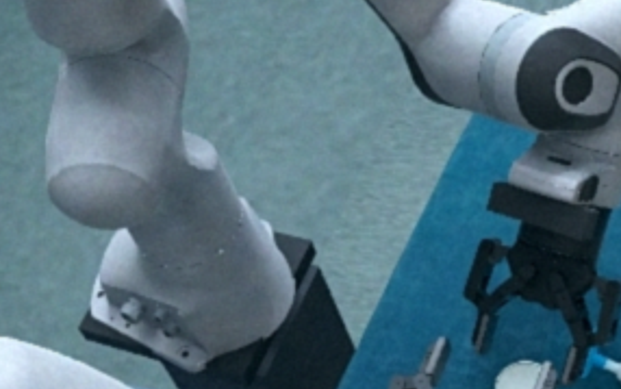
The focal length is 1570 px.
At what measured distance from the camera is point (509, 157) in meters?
1.688

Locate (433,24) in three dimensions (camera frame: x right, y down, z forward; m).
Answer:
(0.105, -0.144, 1.348)

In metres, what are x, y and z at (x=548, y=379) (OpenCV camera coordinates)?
(0.192, 0.149, 1.261)

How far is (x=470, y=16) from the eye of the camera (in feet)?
4.399

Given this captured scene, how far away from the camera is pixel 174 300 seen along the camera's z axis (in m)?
1.553

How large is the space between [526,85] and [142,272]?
0.481 metres

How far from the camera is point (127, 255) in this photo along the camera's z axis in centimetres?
159.5

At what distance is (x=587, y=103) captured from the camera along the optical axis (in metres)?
1.295

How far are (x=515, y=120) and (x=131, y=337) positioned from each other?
537mm

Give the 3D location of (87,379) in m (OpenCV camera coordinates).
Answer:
(-0.129, 0.107, 0.908)

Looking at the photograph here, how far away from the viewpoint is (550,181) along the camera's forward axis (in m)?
1.312

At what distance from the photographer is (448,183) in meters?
1.688

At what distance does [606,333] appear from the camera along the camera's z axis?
136.8 cm

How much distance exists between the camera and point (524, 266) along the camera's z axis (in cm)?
139.7
